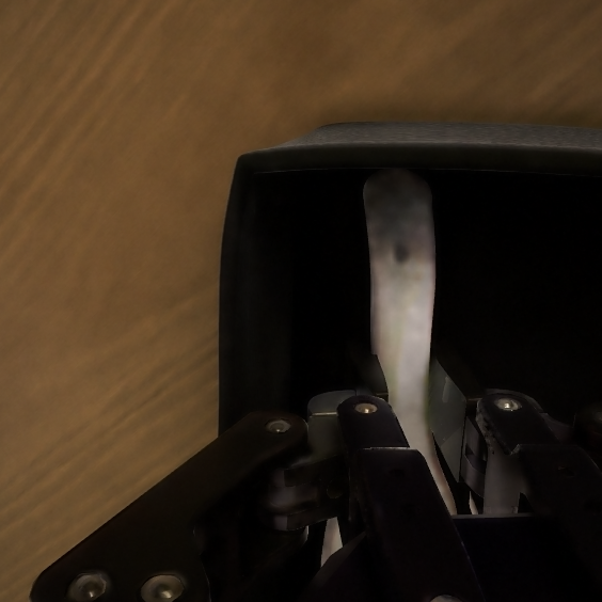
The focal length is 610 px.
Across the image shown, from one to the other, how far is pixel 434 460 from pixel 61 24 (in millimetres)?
177

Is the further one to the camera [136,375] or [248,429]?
[136,375]

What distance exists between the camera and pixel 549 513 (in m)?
0.09

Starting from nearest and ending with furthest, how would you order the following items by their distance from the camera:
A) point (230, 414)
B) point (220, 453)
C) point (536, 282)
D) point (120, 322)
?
point (220, 453) → point (230, 414) → point (536, 282) → point (120, 322)

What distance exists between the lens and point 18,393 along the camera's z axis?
24.3 centimetres

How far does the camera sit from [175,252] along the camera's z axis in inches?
8.20

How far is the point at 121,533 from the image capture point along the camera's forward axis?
3.57 inches

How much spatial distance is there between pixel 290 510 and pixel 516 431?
0.152ft

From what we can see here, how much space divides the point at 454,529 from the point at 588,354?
112 millimetres

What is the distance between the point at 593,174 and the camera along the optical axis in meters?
0.11

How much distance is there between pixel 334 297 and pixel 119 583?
12.8cm

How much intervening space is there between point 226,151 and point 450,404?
0.10 meters

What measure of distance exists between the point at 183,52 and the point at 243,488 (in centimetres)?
13.9

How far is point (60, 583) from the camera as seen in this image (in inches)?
3.21

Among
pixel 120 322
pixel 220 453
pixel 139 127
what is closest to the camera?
pixel 220 453

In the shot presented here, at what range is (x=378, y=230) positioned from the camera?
0.502 feet

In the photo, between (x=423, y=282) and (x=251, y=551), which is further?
(x=423, y=282)

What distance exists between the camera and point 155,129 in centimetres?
19.7

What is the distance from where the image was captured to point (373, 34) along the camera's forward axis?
173 millimetres

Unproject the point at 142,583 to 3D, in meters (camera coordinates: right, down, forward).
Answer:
(-0.021, 0.037, 0.081)

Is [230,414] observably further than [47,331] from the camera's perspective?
No

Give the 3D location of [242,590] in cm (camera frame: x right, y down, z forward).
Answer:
(-1.0, 5.2, 11.1)

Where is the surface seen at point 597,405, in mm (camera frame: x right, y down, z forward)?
(61, 22, 126)
